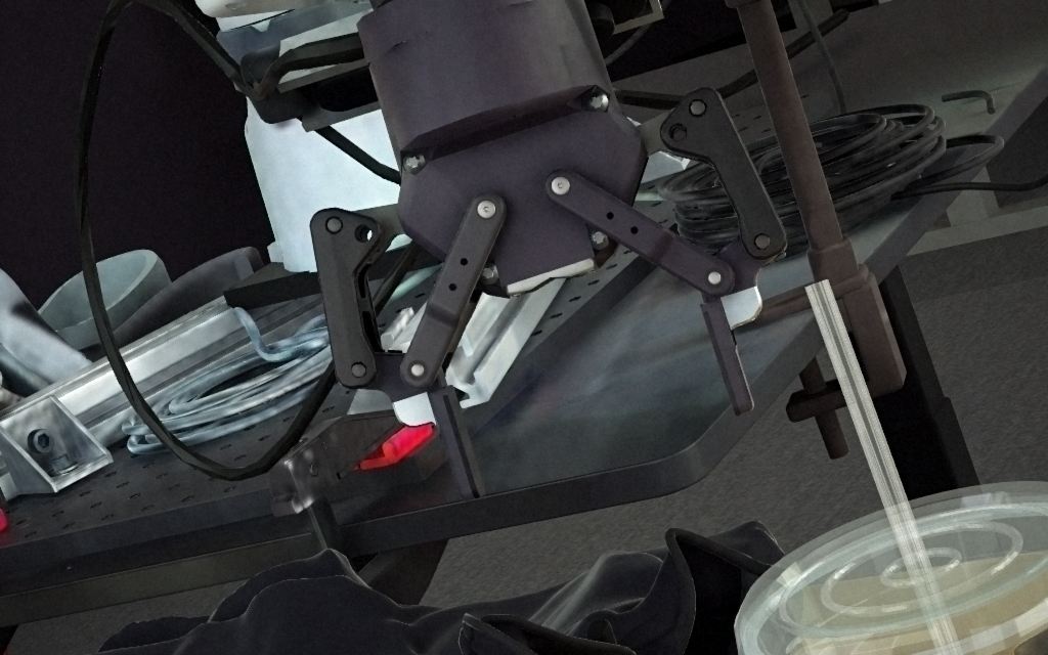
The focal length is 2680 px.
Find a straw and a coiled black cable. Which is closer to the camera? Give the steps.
Straw: pixel (887, 479), depth ≈ 64.5 cm
Coiled black cable: pixel (858, 144), depth ≈ 138.9 cm
Comparison: 64.5 < 138.9
Closer: straw
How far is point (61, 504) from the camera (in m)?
1.387
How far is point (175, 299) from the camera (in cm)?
162.7
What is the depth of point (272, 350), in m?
1.512
